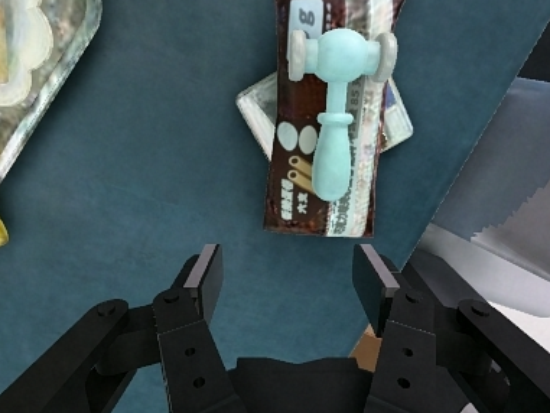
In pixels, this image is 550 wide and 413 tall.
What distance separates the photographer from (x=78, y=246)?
315mm

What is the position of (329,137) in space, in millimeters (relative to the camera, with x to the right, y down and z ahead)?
(40, -52, 210)

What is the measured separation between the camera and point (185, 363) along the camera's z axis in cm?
6.9

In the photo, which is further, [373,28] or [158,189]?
[158,189]

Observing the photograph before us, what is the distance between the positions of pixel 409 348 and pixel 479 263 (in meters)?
0.783

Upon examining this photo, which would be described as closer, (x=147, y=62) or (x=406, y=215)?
(x=147, y=62)

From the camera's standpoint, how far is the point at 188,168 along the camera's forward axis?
281 mm

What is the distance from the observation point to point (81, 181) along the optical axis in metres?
0.289

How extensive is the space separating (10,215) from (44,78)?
14.9 cm

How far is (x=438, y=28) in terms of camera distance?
0.761ft

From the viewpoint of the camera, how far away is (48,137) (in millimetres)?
275

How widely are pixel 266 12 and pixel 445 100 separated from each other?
175 mm

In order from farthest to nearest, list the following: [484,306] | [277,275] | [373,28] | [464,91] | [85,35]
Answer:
[277,275], [464,91], [85,35], [373,28], [484,306]

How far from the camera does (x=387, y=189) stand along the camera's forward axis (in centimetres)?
28.2

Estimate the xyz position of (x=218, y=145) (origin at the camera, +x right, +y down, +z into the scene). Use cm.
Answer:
(-5.3, -6.0, 27.2)

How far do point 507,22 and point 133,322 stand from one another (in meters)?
0.333

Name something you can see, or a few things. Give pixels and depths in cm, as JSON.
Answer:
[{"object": "light blue toy hammer", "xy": [341, 67], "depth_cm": 18.8}, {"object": "digital scale", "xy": [259, 104], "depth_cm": 24.1}]

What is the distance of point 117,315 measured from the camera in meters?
0.091
